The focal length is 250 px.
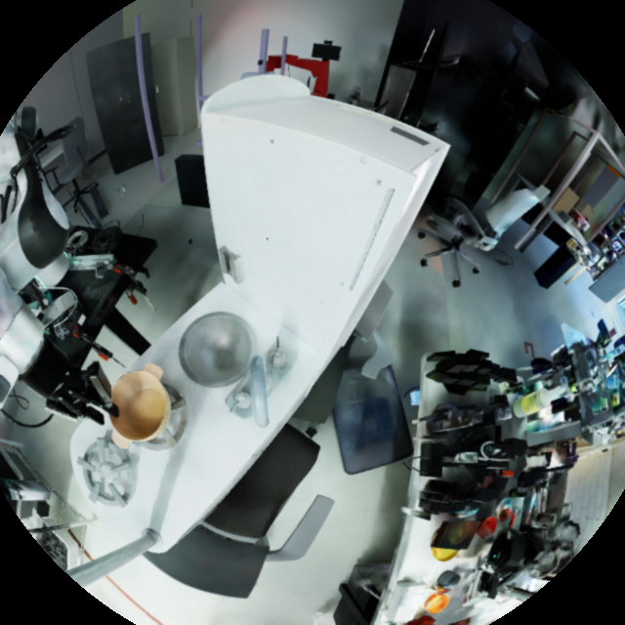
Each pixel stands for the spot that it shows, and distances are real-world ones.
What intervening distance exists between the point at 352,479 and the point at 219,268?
1595mm

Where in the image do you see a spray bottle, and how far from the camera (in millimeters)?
[537,399], 636 millimeters

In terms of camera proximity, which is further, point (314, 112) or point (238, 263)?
point (238, 263)

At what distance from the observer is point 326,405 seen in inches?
33.82

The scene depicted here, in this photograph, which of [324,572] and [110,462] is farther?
[324,572]

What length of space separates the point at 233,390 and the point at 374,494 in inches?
45.27

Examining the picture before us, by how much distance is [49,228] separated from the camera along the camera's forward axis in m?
0.16

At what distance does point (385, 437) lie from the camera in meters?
1.09

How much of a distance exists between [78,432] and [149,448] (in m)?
0.20

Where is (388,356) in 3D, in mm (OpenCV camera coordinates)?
(248, 146, 776)

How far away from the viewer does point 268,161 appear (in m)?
0.24

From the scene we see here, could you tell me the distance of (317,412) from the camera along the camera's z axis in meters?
0.86

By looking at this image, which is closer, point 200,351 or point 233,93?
point 233,93

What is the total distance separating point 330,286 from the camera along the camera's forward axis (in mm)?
337

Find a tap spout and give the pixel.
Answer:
[259,414]

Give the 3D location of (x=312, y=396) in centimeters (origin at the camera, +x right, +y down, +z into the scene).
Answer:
(0.2, 30.9, 86.8)

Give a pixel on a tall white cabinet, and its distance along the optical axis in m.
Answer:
(323, 182), 0.227 m

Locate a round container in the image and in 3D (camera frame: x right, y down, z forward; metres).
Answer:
[139,418], at (-0.302, 0.185, 0.329)

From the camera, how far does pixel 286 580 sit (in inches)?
28.68

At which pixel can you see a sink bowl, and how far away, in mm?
(217, 353), 525 mm

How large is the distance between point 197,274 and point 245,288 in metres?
1.32

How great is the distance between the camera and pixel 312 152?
0.683 feet
